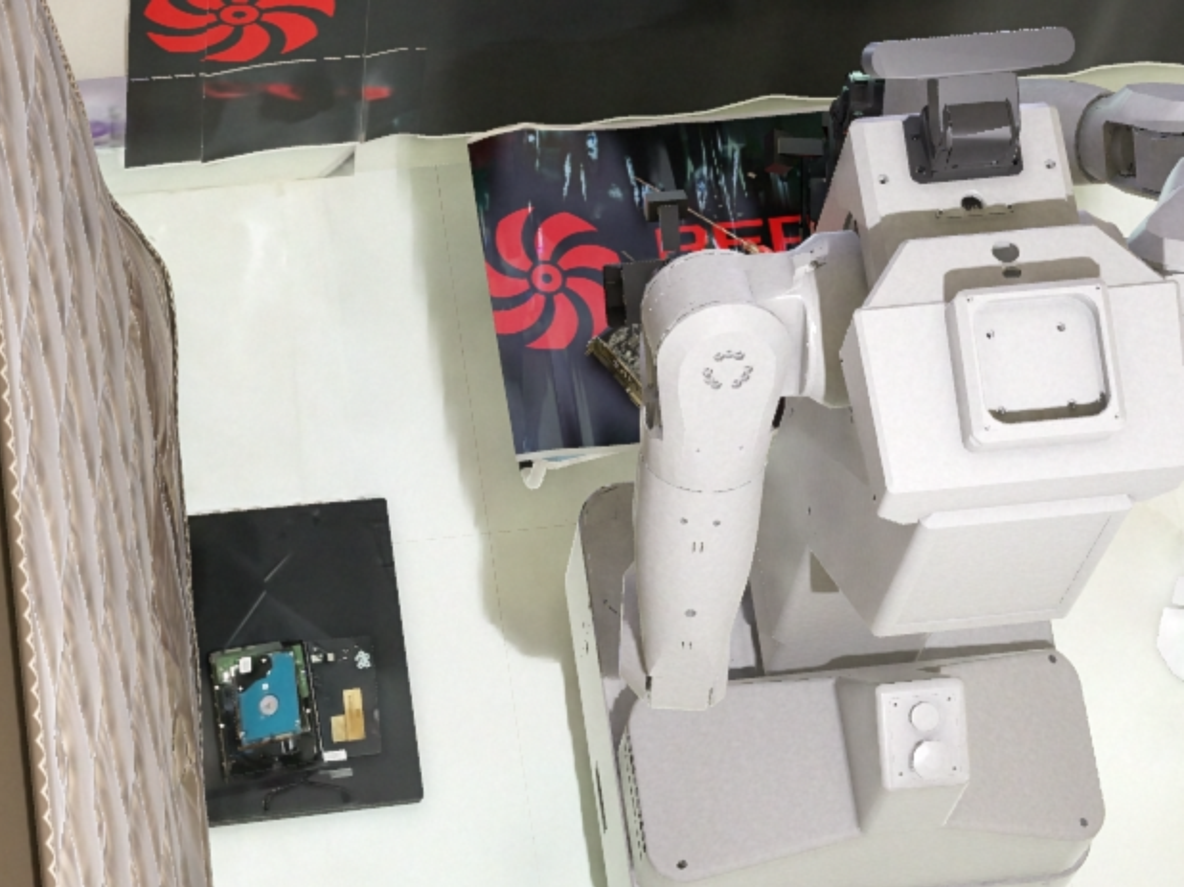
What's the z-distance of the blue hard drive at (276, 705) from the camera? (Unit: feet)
Approximately 13.9 ft.
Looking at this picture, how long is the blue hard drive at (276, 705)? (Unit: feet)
0.4 ft.
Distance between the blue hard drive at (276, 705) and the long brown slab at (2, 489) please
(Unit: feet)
I'd say 4.1 ft.
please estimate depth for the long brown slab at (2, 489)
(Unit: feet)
The depth is 10.0 ft.
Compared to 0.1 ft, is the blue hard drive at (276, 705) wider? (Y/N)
Y.
